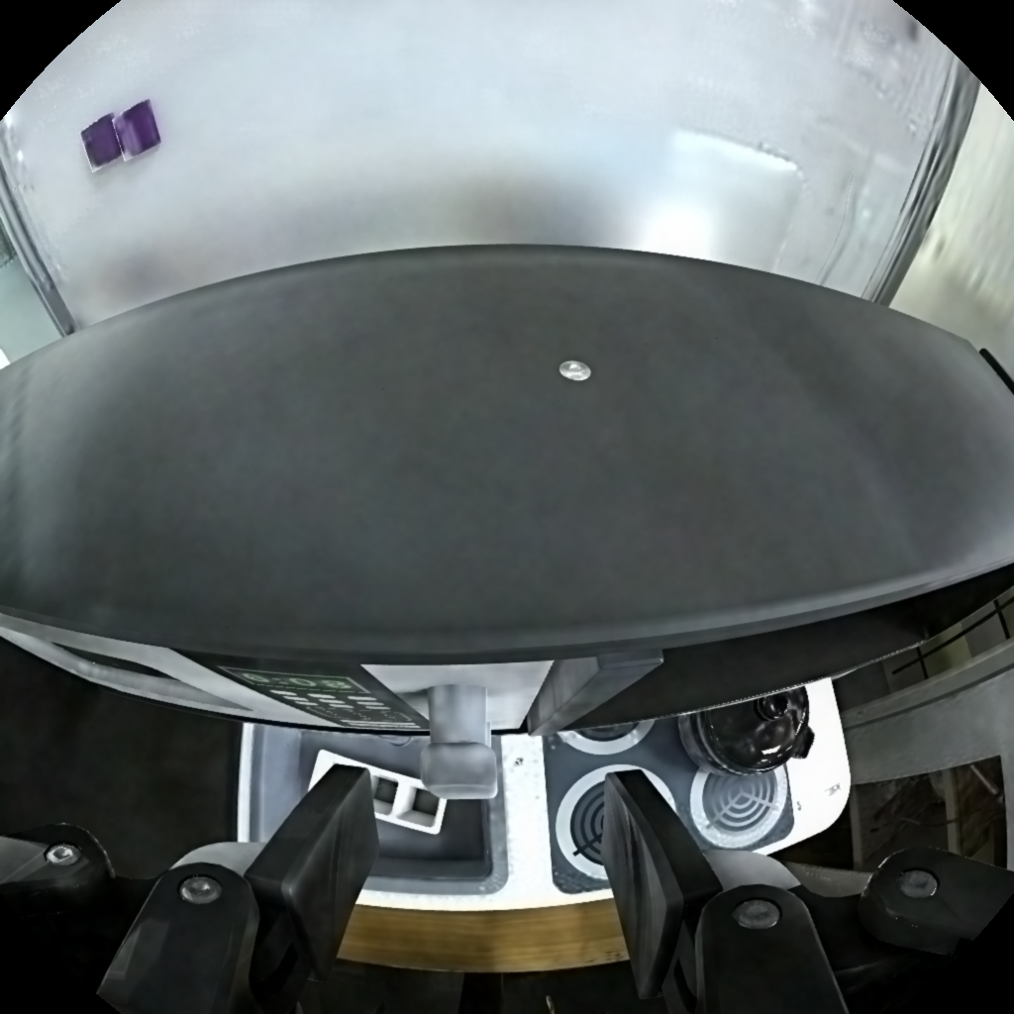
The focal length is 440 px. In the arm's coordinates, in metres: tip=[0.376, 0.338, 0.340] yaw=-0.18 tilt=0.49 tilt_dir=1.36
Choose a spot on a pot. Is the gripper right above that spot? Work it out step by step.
Pot: pixel (688, 721)
Where the gripper would land: (496, 781)
Offset right in the picture ≈ 0.176 m
Offset up in the picture ≈ 0.043 m
Picture right, in the arm's axes = (cos(yaw), sin(yaw)) = (cos(-0.18), sin(-0.18)) = (0.984, -0.179)
Picture up, in the arm's axes = (-sin(yaw), cos(yaw)) = (0.179, 0.984)
Move = offset right * picture right + offset up * picture up = 0.176 * (0.984, -0.179) + 0.043 * (0.179, 0.984) = (0.181, 0.011) m
New position = tip + move = (0.376, 0.338) + (0.181, 0.011) = (0.557, 0.349) m
Distance to move = sqrt(0.181^2 + 0.011^2) = 0.181 m
Lined up (within 0.02 m)? 0.181 >= 0.02, so no
